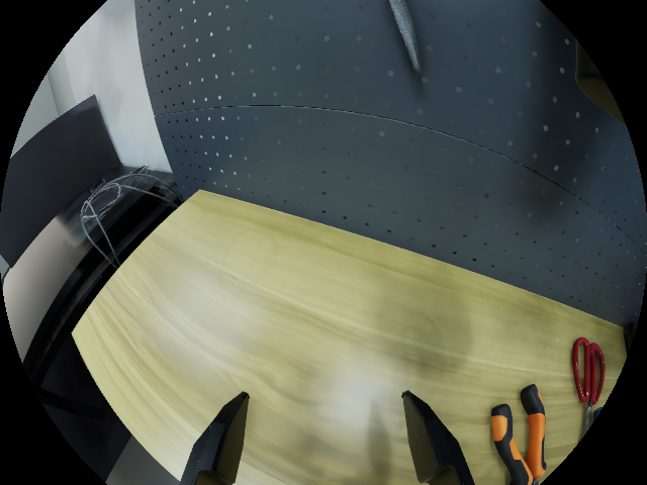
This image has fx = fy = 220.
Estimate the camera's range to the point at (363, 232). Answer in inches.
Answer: 9.6 inches
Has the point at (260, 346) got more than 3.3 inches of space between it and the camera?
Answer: Yes
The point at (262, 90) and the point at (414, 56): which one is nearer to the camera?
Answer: The point at (414, 56)
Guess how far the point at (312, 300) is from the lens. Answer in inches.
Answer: 7.6 inches
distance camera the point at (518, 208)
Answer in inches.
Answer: 5.6 inches
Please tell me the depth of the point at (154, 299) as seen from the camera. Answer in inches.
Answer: 7.2 inches
